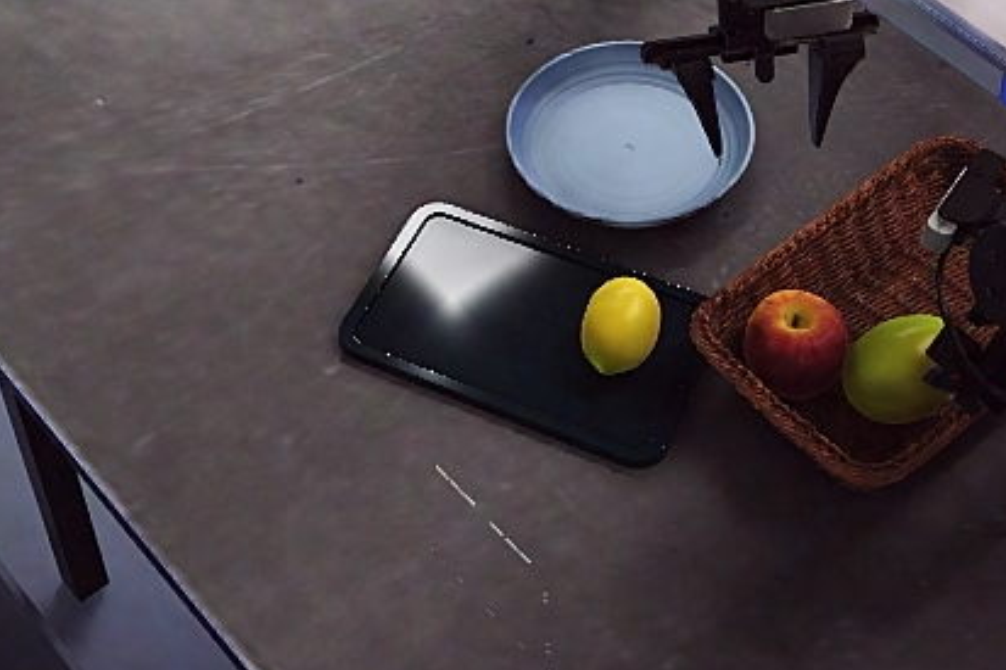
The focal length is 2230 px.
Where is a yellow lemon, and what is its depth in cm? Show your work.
Pixel: (632, 310)
Edge pixels: (621, 277), (621, 372)
Span in pixels = 372 - 277 = 95 px
Real span ≈ 7.0 cm
Distance = focal length · real span / span in pixels = 2230 · 7.0 / 95 = 164.3 cm
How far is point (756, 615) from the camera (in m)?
1.517
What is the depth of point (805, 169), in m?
1.780
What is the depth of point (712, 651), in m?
1.501
